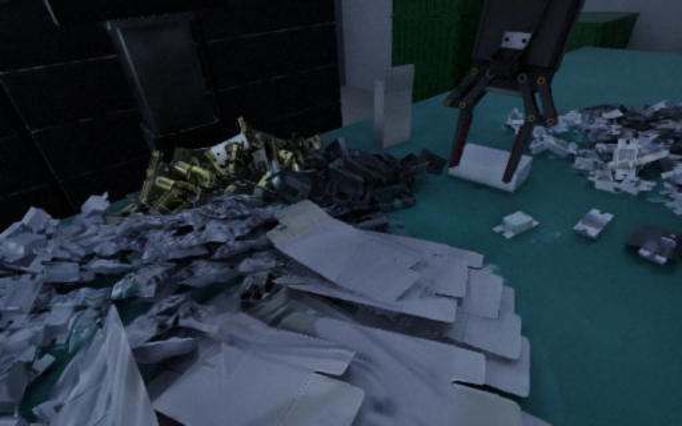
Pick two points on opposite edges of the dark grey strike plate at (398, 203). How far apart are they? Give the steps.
Physical size ≈ 6.1 cm
Edge pixels: (375, 201), (412, 194)
Size in pixels = √((412 - 375)² + (201 - 194)²) = 38 px
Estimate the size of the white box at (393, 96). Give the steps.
Physical size ≈ 15.4 cm
Edge pixels: (390, 146), (395, 66)
Size in pixels = √((395 - 390)² + (146 - 66)²) = 80 px
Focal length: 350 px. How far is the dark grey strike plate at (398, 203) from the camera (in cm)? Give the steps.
Distance = focal length · physical size / size in pixels = 350 · 6.1 / 38 = 56.2 cm
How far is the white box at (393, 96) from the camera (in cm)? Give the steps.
Distance = focal length · physical size / size in pixels = 350 · 15.4 / 80 = 67.4 cm
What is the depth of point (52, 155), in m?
1.164
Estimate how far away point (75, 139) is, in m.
1.184
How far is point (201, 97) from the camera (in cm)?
81.6
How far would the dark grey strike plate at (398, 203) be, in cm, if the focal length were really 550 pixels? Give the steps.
Distance = focal length · physical size / size in pixels = 550 · 6.1 / 38 = 88.3 cm
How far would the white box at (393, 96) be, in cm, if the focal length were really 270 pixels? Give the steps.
Distance = focal length · physical size / size in pixels = 270 · 15.4 / 80 = 52.0 cm
